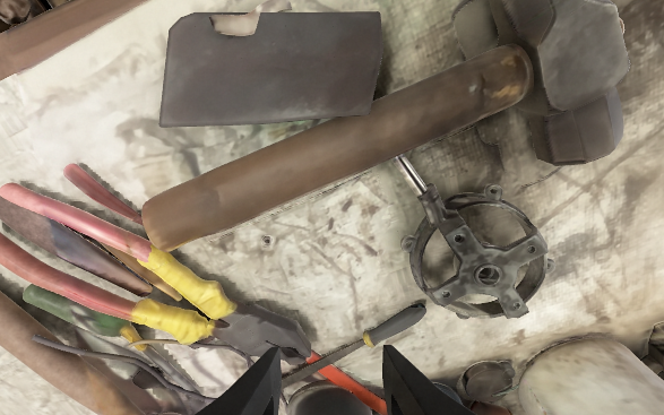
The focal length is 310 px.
**How far from the camera would you say the pliers at (240, 327) is, in mm?**
about 236 mm

**Depth comparison between point (528, 372) and the dark grey sheet at (203, 62): which is farther?**
point (528, 372)

**whats closer to the camera point (283, 101) or the metal file at (413, 310)**
point (283, 101)

**If I'm looking through this camera, how far away is the hammer at (560, 72), in mm?**
about 154 mm

